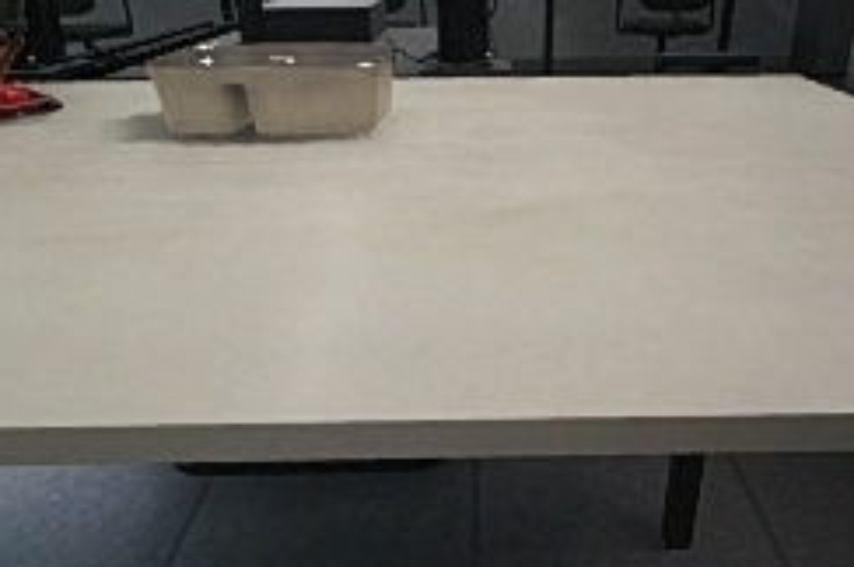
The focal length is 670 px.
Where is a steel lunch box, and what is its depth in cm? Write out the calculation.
Location: (292, 106)
Opposite edges: (154, 89), (391, 89)
Apparent size = 391 − 154 = 237 px
Physical size ≈ 20.9 cm
Distance = focal length × physical size / apparent size = 670 × 20.9 / 237 = 59.1 cm
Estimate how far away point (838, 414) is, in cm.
24.7
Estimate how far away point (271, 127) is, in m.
0.605
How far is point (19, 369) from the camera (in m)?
0.275
